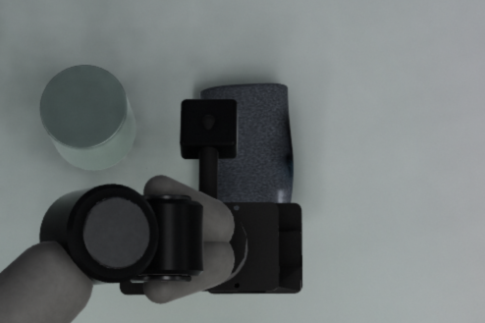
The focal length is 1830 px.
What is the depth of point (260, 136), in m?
1.575
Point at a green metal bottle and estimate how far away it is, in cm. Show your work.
Pixel: (76, 116)
Endpoints: (50, 136), (127, 98)
Size in pixels = sqrt((127 - 50)**2 + (136 - 98)**2) = 86 px
Physical size ~ 7.0 cm
Distance from the camera = focal length * physical size / size in pixels = 1830 * 7.0 / 86 = 149.0 cm
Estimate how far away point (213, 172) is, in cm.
133.1
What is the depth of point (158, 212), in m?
1.219
